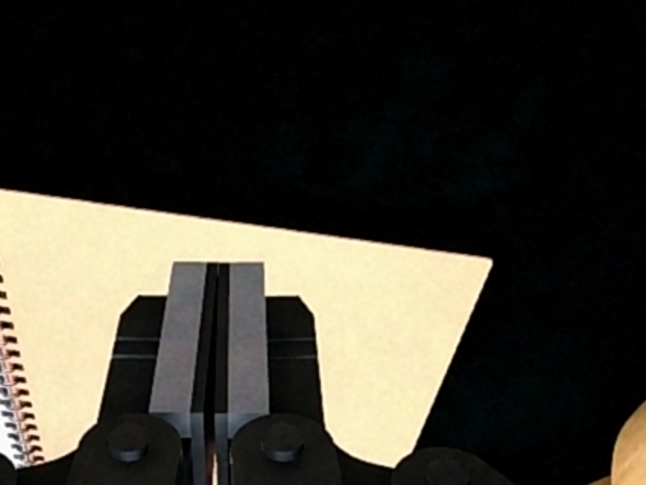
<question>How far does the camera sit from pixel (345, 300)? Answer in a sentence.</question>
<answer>From the lens, pixel (345, 300) is about 32.3 centimetres away.</answer>
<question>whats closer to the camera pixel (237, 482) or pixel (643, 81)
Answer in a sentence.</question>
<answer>Comparing pixel (237, 482) with pixel (643, 81), the nearer to the camera is pixel (237, 482).</answer>
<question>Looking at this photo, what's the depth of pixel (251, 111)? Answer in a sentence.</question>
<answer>The range from the camera to pixel (251, 111) is 28.2 centimetres.</answer>
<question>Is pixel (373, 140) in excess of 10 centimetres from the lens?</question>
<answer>Yes</answer>
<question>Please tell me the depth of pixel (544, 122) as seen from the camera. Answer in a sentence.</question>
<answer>In this image, the depth of pixel (544, 122) is roughly 27.8 centimetres.</answer>
